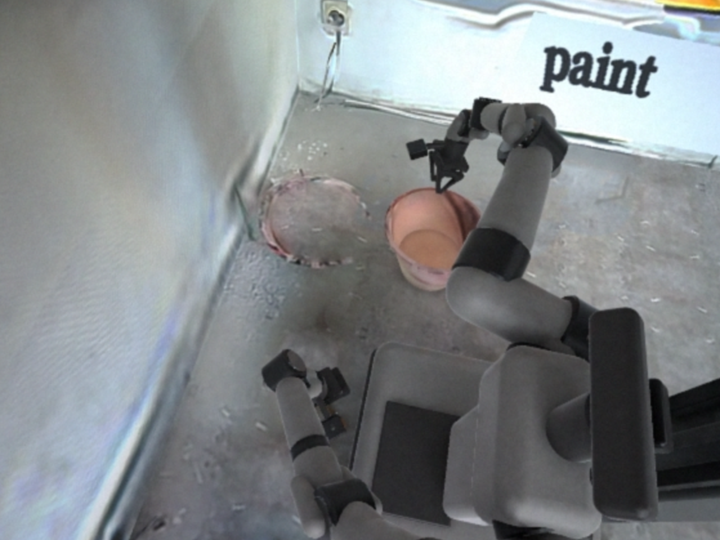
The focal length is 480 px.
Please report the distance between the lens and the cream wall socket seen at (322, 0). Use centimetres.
Approx. 131.5 cm
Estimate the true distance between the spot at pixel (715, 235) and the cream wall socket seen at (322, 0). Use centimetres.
Approx. 133.2 cm
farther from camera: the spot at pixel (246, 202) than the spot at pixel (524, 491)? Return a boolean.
True
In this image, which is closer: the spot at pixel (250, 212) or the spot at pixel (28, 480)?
The spot at pixel (28, 480)
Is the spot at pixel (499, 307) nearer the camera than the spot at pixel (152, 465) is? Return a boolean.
True
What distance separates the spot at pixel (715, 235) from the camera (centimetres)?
Approx. 145.9 cm
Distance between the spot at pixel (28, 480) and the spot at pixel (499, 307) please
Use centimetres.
Approx. 63.7 cm
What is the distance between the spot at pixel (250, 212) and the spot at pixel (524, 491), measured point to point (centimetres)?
Approx. 105.9 cm
